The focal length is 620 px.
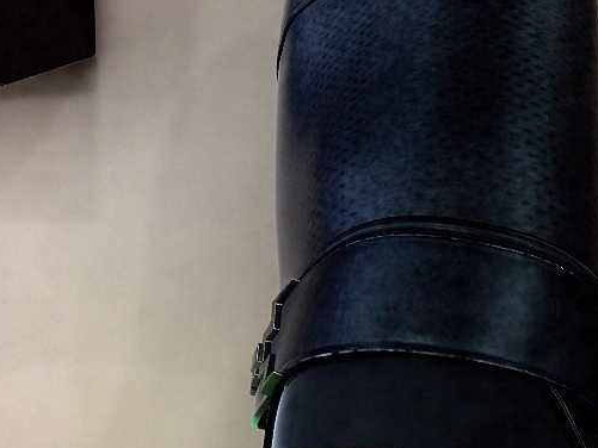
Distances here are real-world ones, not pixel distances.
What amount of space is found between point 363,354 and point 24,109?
0.26 metres

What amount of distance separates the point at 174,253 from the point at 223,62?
8.9 centimetres

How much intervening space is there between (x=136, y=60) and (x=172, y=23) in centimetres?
2.4

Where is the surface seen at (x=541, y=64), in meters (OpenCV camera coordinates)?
(0.049, -0.032, 0.127)

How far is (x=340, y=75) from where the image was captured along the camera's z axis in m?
0.14

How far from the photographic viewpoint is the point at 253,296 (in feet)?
0.90

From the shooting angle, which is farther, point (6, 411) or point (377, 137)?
point (6, 411)

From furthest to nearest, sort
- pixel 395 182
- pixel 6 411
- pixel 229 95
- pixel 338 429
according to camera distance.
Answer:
pixel 6 411
pixel 229 95
pixel 395 182
pixel 338 429

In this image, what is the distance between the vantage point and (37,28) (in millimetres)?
250

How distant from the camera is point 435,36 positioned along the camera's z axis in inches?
5.23

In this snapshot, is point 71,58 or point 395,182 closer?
point 395,182

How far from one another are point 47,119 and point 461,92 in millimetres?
237

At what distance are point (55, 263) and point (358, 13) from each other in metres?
0.22

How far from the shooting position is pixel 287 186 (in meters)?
0.15

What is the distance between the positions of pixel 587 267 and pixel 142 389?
23.5 cm

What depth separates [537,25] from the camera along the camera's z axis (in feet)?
0.43

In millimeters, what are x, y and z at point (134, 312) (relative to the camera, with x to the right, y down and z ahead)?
(-79, 43, 294)

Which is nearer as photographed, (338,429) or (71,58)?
(338,429)

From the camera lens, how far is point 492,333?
0.10 m

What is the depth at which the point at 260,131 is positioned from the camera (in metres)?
0.27

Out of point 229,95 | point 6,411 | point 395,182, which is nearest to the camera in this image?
point 395,182

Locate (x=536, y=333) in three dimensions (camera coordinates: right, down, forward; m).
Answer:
(0.038, 0.018, 0.101)

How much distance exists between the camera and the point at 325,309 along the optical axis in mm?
112
